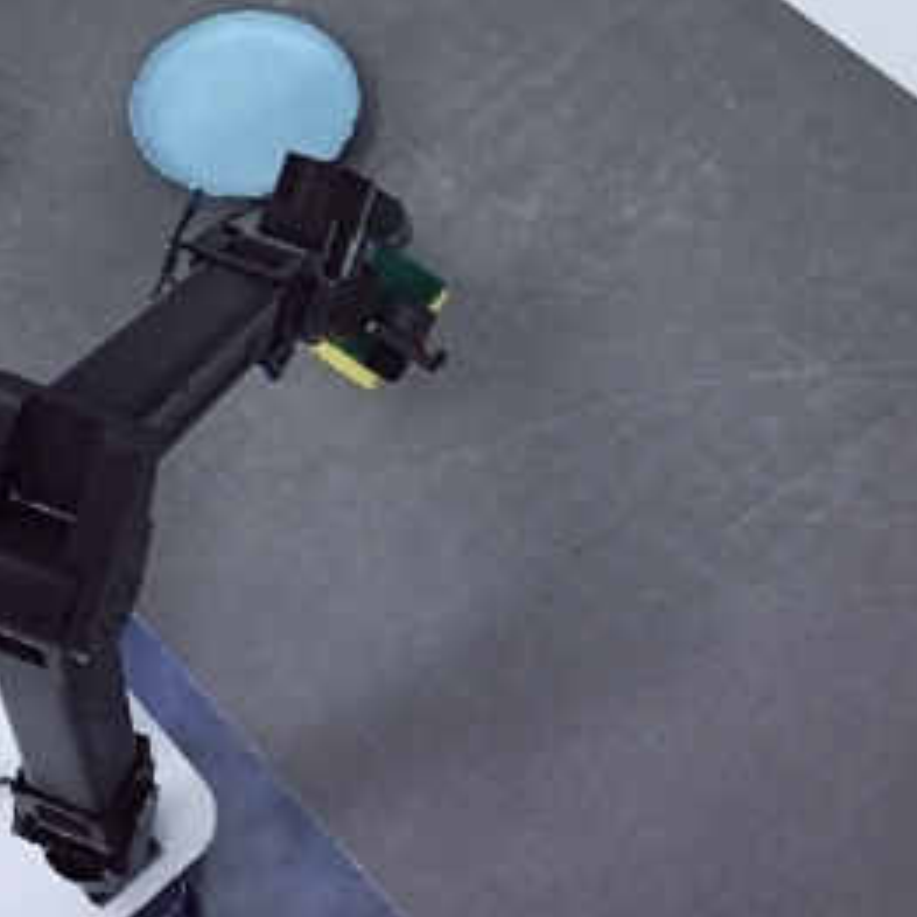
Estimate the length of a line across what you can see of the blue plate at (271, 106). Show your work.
True span ~ 19.8 cm
Opposite edges: (147, 158), (339, 46)
Apparent span = sqrt((339 - 147)**2 + (158 - 46)**2) = 222 px
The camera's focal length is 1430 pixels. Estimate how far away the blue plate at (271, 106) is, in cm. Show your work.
Depth = focal length * true span / apparent span = 1430 * 19.8 / 222 = 127.5 cm
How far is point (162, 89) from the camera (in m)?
1.265
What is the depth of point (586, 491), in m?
1.104
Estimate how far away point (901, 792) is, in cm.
100.4
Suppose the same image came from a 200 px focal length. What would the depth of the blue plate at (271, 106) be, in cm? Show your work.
Depth = focal length * true span / apparent span = 200 * 19.8 / 222 = 17.8 cm
